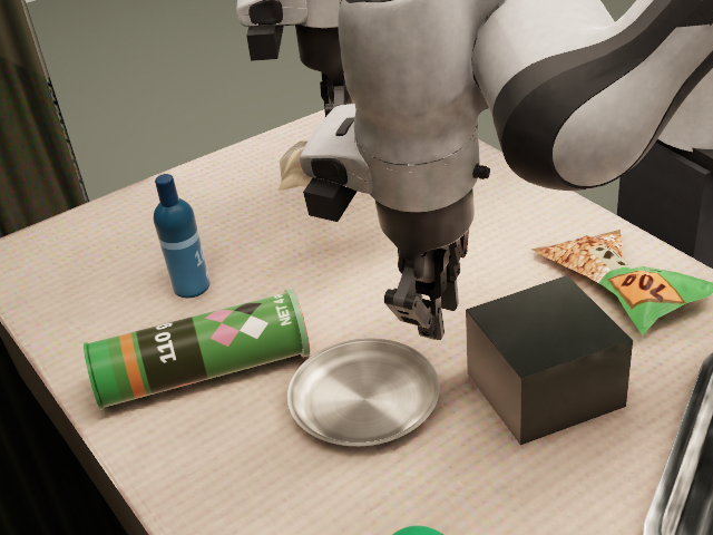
> Hey, which is nearer the camera, the blue bottle @ column 186, row 243 or point column 661, row 162?
blue bottle @ column 186, row 243
> Would you say the snack bag @ column 675, row 291 or point column 404, row 9 is farther from the camera?
snack bag @ column 675, row 291
> Please give distance of point column 379, row 19 from point column 521, row 74. I need it in millimetres. Just the number.
93
> I'm trying to tell which is farther from the camera, point column 521, row 74 or the black box @ column 524, row 340.
black box @ column 524, row 340
> Find the depth of the metal plate @ column 390, row 390. I need it in millimetres. Just the number.
942
> How far from the camera would you say point column 379, row 19 is, in millimetres? Just the number.
602
> distance from camera to point column 652, row 200, in millimetres? Just the number.
1296
